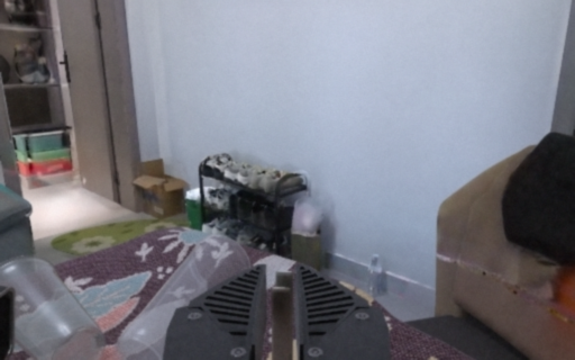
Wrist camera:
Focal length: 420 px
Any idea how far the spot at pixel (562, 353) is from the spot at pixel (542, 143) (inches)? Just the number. 15.9
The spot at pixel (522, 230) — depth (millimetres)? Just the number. 829
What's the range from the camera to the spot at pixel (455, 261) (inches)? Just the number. 39.0
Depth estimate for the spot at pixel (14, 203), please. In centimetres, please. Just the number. 159.7
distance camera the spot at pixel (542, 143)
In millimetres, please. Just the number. 856
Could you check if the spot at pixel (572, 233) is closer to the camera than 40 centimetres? no
